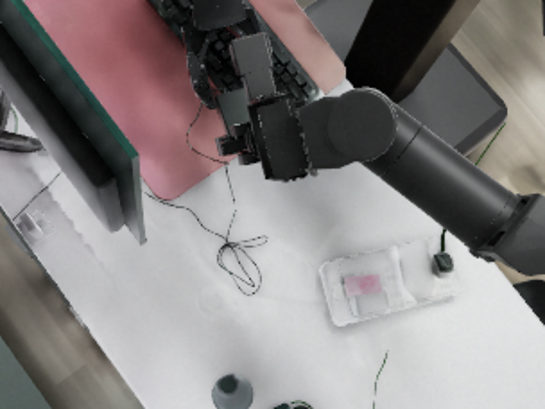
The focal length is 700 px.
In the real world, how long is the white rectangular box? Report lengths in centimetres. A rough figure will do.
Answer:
approximately 19 cm
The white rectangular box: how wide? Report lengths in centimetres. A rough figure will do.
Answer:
approximately 11 cm
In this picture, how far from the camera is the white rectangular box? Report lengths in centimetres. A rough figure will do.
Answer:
approximately 114 cm
